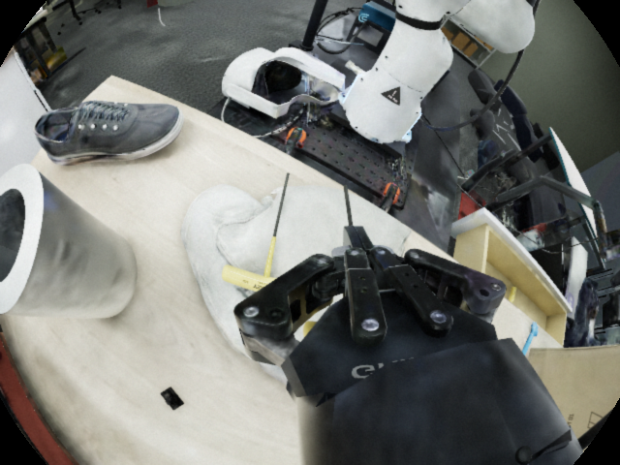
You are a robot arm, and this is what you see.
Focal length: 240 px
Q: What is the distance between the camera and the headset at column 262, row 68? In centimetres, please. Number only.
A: 39.7
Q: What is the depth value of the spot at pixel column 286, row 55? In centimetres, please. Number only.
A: 35.7
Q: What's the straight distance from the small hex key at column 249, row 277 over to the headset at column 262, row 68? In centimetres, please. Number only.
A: 41.5
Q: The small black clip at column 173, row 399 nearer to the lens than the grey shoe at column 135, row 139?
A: yes
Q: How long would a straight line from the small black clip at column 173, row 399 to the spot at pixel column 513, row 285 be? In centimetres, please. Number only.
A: 91.3
